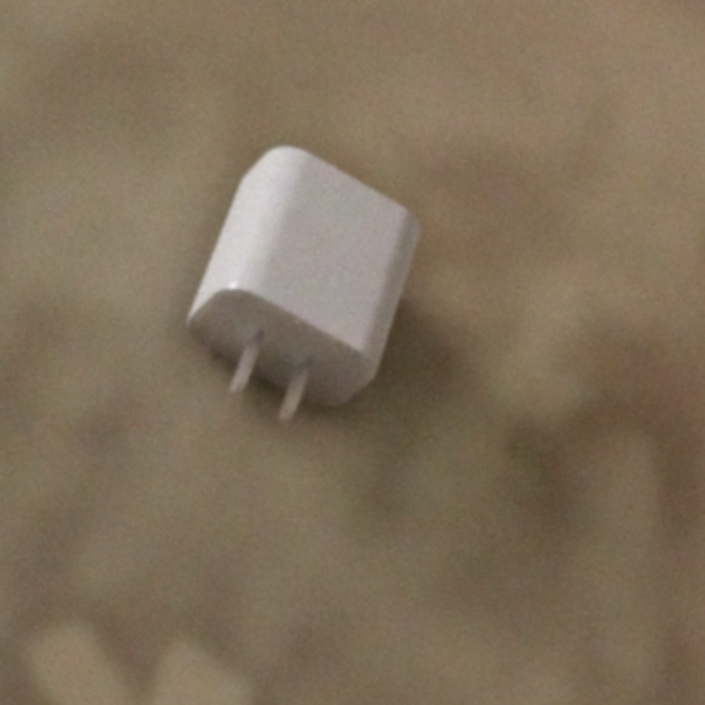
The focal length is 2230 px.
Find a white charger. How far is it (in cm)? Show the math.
Position in the image: (328, 245)
Opposite edges: (268, 379), (347, 175)
Apparent size = sqrt((347 - 268)^2 + (379 - 175)^2) = 219 px
Physical size ≈ 5.0 cm
Depth = focal length * physical size / apparent size = 2230 * 5.0 / 219 = 50.9 cm
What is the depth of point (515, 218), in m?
0.58
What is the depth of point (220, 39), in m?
0.56
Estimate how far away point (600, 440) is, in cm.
55.3
